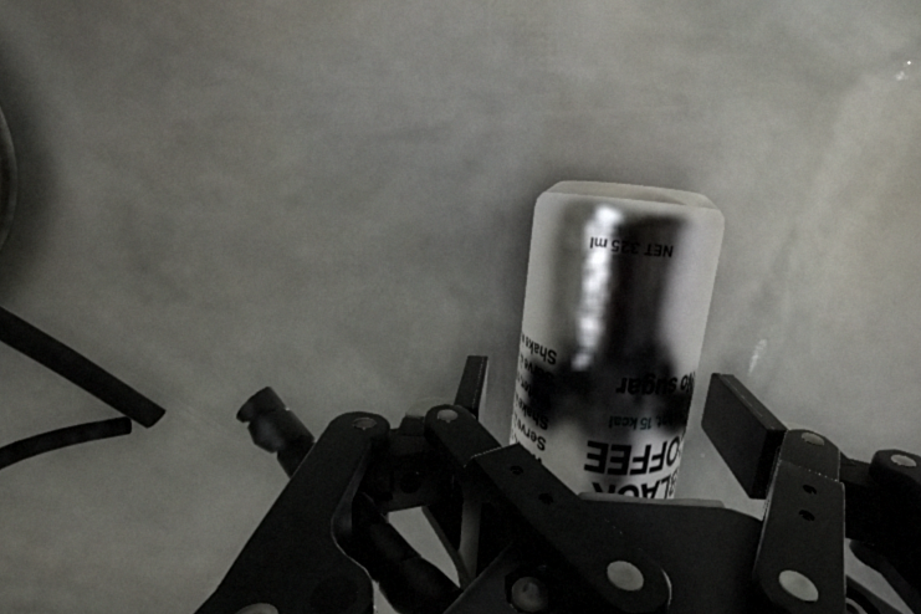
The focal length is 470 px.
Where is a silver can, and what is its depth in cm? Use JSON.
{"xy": [603, 260], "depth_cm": 12.1}
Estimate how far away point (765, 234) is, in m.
0.196
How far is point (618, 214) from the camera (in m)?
0.119
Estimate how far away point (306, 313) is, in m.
0.156
